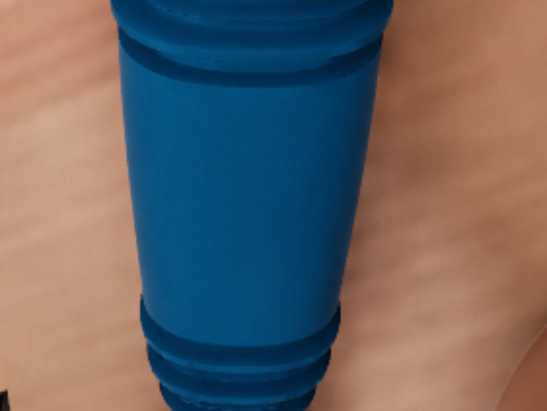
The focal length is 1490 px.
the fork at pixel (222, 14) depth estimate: 11.6 centimeters
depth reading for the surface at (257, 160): 12.6 centimeters
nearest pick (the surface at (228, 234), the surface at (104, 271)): the surface at (228, 234)
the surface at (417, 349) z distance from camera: 17.1 centimeters
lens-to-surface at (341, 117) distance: 12.5 centimeters
